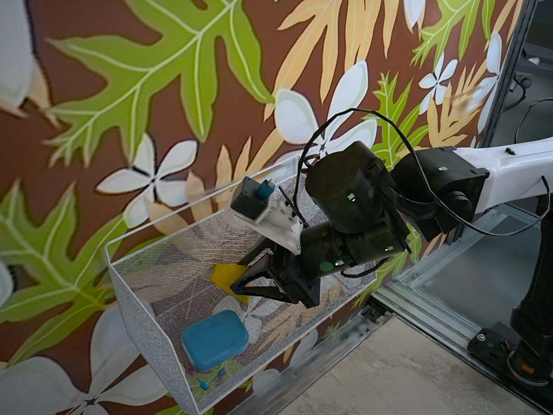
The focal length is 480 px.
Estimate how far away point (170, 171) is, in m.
0.477
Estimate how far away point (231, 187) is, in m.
0.545
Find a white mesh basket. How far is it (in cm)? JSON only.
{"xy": [127, 301], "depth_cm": 47.7}
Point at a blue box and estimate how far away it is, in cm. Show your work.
Position in the image: (199, 342)
Edge pixels: (186, 354), (243, 324)
Size in the image = √((243 - 186)² + (354 - 324)²) = 64 px
Actual size ≈ 6.9 cm
Depth = focal length × actual size / size in the image = 480 × 6.9 / 64 = 51.8 cm
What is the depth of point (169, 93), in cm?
43.5
